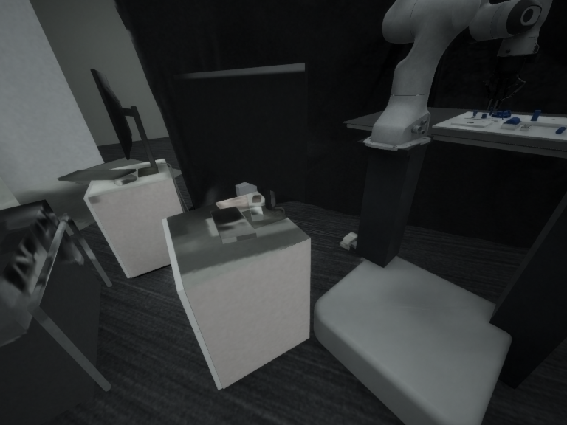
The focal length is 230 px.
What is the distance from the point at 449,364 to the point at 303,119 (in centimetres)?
80.5

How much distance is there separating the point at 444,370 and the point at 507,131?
32.32 inches

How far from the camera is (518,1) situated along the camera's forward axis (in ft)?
2.40

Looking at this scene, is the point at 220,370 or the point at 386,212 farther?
the point at 386,212

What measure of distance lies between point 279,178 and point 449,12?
56.9cm

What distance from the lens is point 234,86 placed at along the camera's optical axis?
2.036ft

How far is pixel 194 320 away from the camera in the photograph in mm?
631

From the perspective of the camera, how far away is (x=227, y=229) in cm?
74.3

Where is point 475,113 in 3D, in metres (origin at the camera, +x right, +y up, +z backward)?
(0.844, 0.442, -1.091)

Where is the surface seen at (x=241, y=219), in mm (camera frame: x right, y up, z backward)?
(-149, -24, -792)

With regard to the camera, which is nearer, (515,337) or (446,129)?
(515,337)

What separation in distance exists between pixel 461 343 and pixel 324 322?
16.42 inches

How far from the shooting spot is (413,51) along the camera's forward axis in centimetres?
67.8

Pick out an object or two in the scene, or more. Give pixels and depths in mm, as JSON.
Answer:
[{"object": "white board", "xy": [548, 130], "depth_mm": 843}, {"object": "cabinet", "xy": [250, 289], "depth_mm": 684}]

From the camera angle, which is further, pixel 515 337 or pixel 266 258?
pixel 515 337

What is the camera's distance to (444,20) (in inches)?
23.67

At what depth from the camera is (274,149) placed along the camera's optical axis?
2.058ft

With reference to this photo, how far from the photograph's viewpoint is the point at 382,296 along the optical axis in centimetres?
91.9
